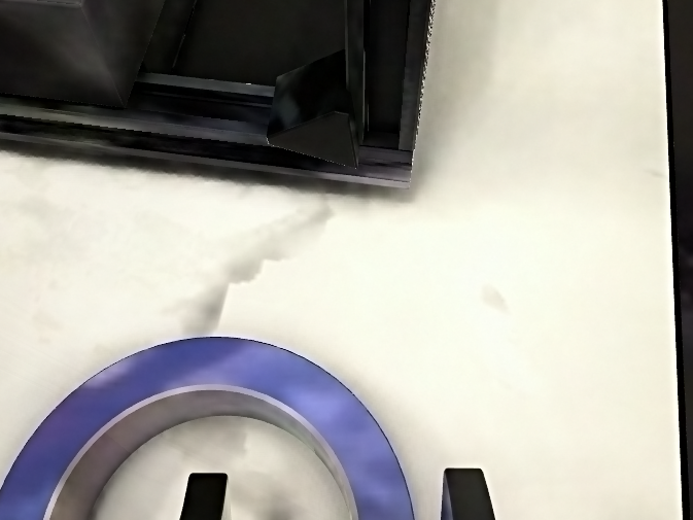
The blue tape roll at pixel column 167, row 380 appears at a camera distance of 19.5 cm.
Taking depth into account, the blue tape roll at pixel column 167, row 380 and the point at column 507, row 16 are 18.8 cm apart.
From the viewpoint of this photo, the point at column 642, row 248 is 23.9 cm away.
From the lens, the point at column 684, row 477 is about 20.8 cm away.
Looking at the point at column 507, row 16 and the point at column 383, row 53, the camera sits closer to the point at column 383, row 53.
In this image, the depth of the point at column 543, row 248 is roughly 24.0 cm.
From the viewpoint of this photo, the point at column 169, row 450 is 21.2 cm away.
